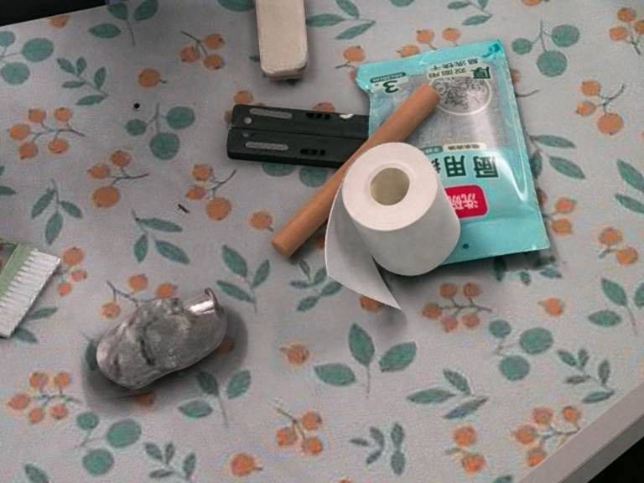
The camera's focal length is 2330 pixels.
From where this photo was taken, how far away is point (295, 397)?
[1] 4.71 m
[2] 1.17 m
[3] 2.34 m
[3] 2.34 m
Kindly provide the distance between the white toilet paper roll at (409, 224) and point (295, 397).
[1] 0.43 m
[2] 0.21 m
[3] 0.87 m
[2] 0.21 m
depth of point (10, 179)
[1] 0.68 m
[2] 1.29 m
[3] 2.48 m
[3] 2.48 m
For this image, determine the depth of point (208, 338).
[1] 2.35 m
[2] 0.54 m
[3] 1.44 m
[4] 0.88 m
[1] 2.35 m
Judge whether the green brush at (21, 289) lies more than 4 m away from the camera.
[1] No
[2] Yes
[1] No
How far back from the lens is the brown wooden stick at (415, 113)?
[1] 8.27 m
[2] 15.20 m
[3] 4.50 m
[4] 2.44 m
[4] 2.44 m
Range to the white toilet paper roll at (409, 224)?
[1] 1.03 m
[2] 3.42 m
[3] 2.29 m
[4] 1.54 m
[3] 2.29 m
What's the z-distance of point (137, 412) from the camera?
[1] 8.56 m
[2] 2.34 m
[3] 4.48 m
[2] 2.34 m
